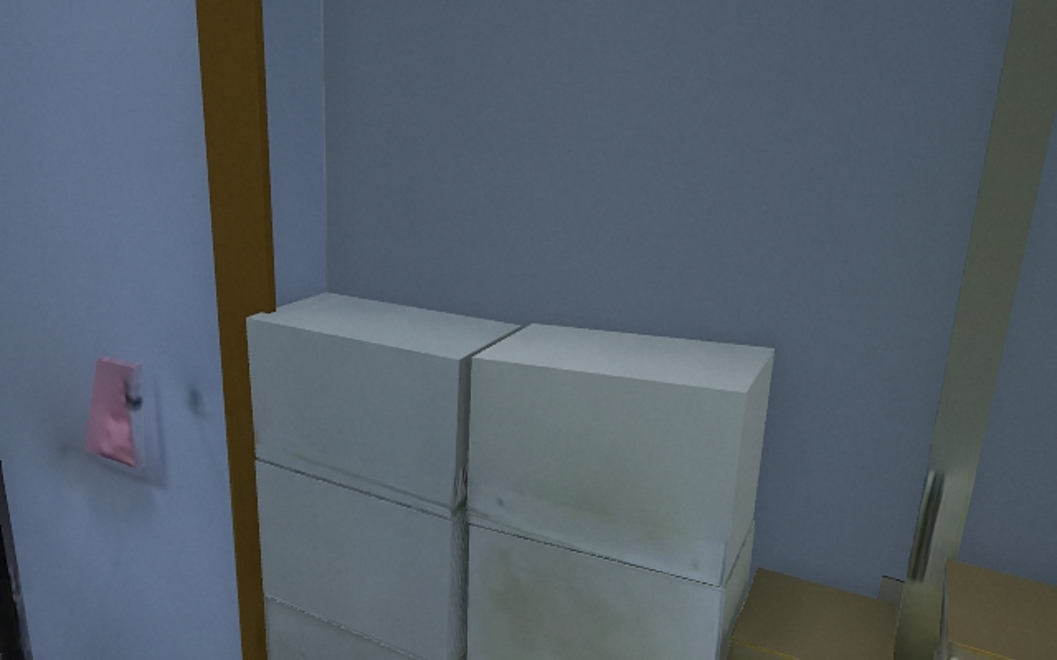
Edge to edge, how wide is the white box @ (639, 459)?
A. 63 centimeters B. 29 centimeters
B.
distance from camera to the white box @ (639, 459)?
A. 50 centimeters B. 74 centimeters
B.
